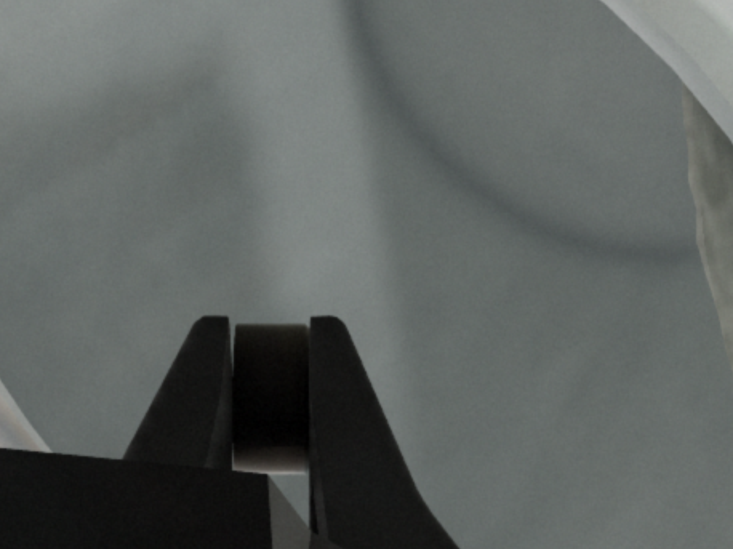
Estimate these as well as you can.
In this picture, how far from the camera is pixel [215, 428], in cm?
approximately 12 cm
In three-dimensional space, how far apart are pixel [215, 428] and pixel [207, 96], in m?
approximately 0.10 m
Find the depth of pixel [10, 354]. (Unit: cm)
approximately 18 cm
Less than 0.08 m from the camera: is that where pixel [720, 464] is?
no
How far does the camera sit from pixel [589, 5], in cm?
approximately 21 cm
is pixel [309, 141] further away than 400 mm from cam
no
